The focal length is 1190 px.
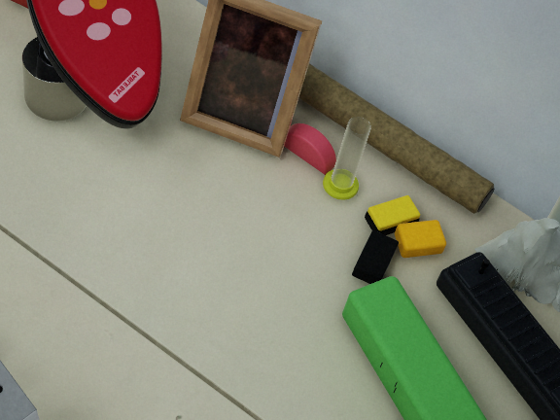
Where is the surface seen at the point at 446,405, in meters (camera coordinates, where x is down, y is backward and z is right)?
(0.183, -1.114, 0.156)

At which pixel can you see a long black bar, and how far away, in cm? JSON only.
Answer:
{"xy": [506, 320], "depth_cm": 118.4}

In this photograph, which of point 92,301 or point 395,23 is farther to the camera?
point 395,23

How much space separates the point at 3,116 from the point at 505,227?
22.00 inches

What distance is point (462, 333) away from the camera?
3.987ft

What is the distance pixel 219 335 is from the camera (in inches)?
46.22

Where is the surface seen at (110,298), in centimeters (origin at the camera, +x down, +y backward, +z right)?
(8.8, -118.0, -16.8)

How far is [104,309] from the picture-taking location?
1172mm

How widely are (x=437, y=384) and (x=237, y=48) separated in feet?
1.343

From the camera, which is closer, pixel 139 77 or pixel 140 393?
pixel 140 393

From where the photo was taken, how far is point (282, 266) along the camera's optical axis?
1.230m

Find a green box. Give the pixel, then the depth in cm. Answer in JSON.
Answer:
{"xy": [415, 381], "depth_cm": 112.4}

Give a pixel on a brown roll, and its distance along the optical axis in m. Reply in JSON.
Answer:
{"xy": [406, 140], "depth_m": 1.299}

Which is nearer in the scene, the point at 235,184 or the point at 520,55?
the point at 520,55

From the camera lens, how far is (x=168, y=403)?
1.125 meters

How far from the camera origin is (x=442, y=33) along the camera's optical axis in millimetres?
1226

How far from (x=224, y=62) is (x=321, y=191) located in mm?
174

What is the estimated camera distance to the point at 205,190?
127.1 centimetres

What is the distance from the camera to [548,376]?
115.4 cm

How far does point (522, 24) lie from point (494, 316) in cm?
28.7
